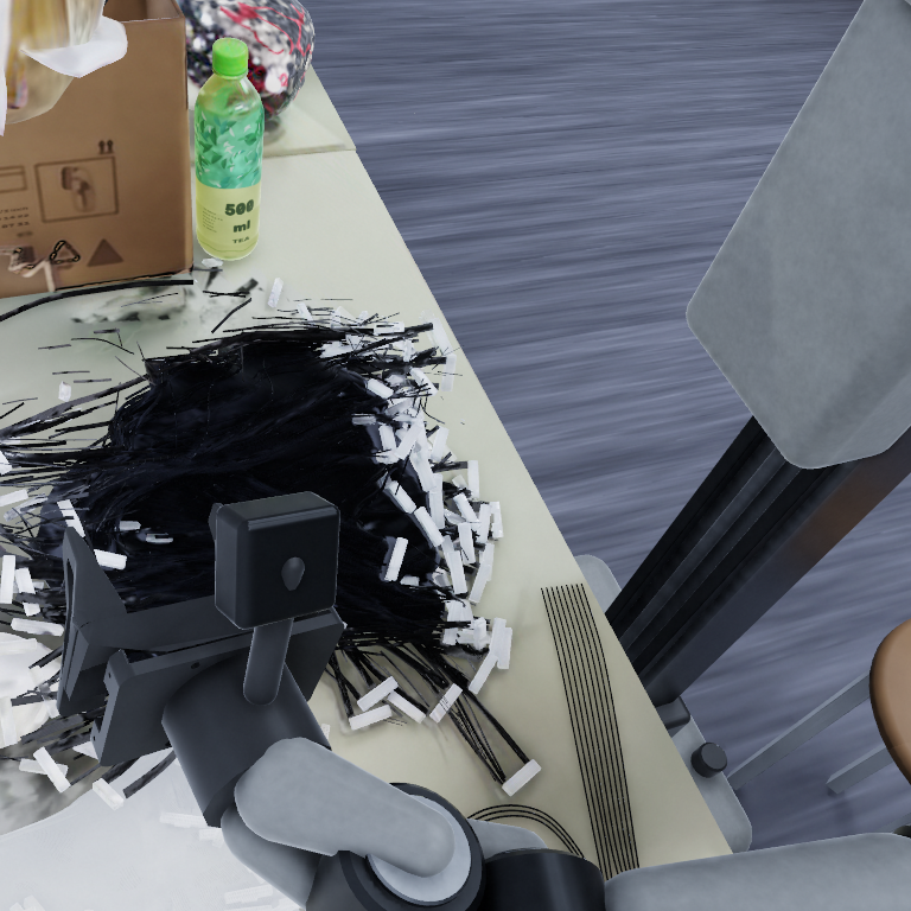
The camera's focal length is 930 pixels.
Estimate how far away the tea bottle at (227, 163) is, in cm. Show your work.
Real size ≈ 6.2 cm
Edges: (194, 163), (262, 163)
Size in pixels = 262 - 194 = 68 px
Depth = focal length · real size / size in pixels = 930 · 6.2 / 68 = 84.8 cm
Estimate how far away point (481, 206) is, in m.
2.275
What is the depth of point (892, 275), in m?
0.549
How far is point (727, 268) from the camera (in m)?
0.675
